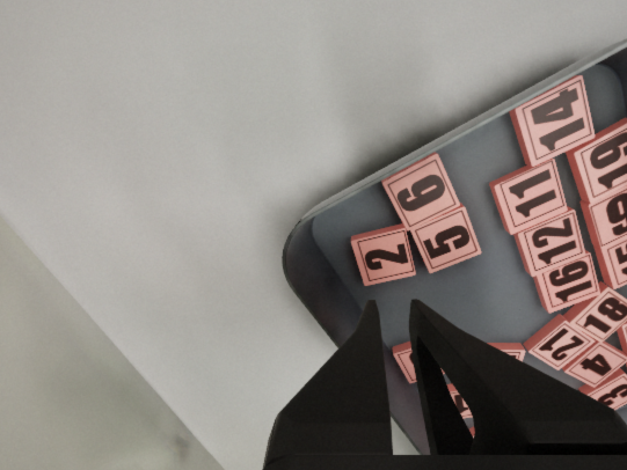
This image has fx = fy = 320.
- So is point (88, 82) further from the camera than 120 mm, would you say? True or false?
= true
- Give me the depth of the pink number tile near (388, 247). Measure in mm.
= 170
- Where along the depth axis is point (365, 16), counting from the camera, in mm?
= 139
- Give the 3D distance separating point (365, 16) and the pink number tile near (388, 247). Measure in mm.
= 108
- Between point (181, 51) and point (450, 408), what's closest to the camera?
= point (450, 408)
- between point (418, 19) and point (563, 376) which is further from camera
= point (563, 376)
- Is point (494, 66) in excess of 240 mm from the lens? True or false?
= false
